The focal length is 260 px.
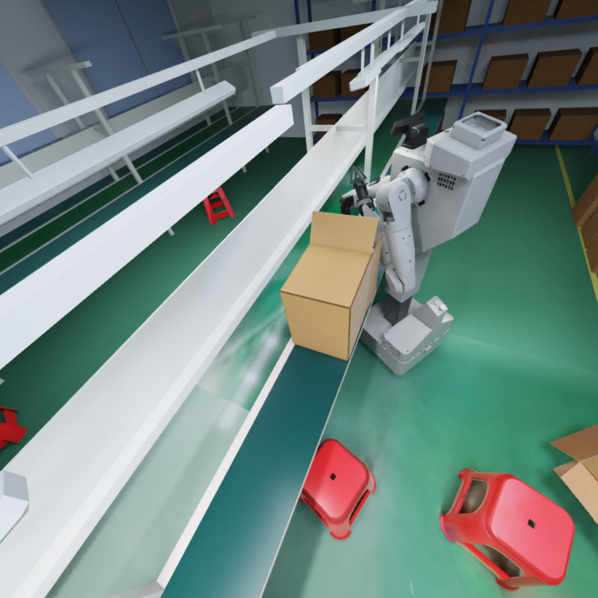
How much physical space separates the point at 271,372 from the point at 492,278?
2310 mm

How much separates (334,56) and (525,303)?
2.45 meters

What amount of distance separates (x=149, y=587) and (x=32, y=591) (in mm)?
308

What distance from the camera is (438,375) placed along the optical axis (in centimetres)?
192.7

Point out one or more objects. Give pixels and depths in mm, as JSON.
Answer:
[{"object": "red plastic stool", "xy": [514, 513], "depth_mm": 1073}, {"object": "brown cardboard supply box", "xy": [330, 278], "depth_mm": 1082}]

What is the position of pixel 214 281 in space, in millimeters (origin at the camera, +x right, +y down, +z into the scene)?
(-347, -72, 1059)

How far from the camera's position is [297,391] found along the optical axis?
122.4cm

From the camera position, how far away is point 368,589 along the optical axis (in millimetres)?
1289

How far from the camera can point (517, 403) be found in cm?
173.3

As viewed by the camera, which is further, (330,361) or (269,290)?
(269,290)

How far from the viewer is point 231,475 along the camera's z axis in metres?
1.04

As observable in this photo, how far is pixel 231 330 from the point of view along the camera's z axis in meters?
1.16

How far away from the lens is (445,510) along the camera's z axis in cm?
144.2

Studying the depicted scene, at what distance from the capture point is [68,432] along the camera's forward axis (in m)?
0.69

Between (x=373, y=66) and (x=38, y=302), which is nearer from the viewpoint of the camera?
(x=38, y=302)

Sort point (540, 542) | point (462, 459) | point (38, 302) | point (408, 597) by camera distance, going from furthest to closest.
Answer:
point (462, 459) > point (408, 597) > point (540, 542) > point (38, 302)

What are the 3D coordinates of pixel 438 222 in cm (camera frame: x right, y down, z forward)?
(61.1, -33.6, 115.2)

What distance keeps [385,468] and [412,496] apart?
0.609ft
